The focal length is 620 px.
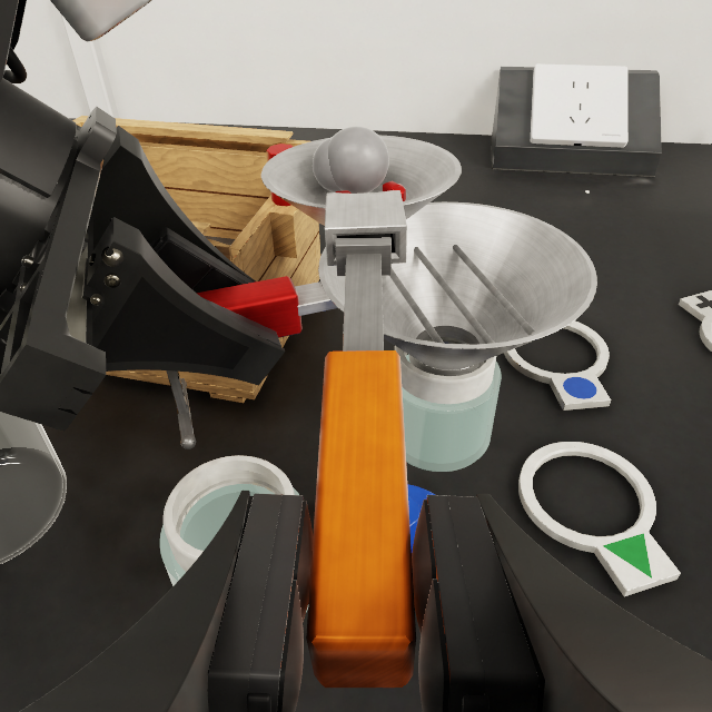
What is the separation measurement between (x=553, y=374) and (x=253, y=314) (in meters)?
0.193

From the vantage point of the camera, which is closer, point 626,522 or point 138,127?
point 626,522

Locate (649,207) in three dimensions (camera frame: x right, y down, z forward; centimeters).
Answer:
(24.4, -12.4, 51.9)

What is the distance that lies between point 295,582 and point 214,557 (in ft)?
0.045

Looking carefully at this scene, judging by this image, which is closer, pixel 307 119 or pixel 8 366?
pixel 8 366

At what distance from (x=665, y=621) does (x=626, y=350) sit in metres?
0.173

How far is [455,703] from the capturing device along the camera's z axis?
7.5 centimetres

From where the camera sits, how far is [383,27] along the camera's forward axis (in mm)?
600

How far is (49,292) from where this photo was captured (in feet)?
0.486

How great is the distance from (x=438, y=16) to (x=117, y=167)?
1.579 feet

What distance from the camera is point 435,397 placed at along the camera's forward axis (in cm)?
27.8

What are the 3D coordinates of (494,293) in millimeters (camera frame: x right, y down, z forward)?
(60, -27, 268)

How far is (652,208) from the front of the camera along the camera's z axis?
0.517 metres

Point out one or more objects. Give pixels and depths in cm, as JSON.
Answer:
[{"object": "dot tag", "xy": [569, 389], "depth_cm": 34.3}, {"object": "triangle tag", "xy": [632, 556], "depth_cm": 26.3}, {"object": "grey sphere", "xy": [338, 154], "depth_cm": 22.6}]

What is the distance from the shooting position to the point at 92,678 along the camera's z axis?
0.069 m

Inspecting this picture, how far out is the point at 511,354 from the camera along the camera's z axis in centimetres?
36.7

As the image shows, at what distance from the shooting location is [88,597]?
0.849 feet
